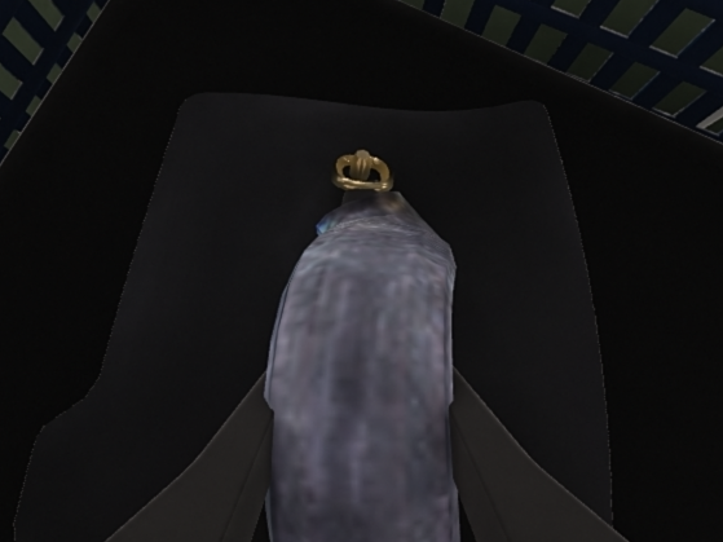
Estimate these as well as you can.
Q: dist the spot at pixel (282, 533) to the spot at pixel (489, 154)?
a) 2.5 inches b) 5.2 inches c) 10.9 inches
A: b
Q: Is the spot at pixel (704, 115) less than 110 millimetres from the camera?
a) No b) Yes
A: a
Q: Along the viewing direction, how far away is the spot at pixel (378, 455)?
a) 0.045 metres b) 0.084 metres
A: b
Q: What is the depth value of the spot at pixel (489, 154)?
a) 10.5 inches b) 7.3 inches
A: b
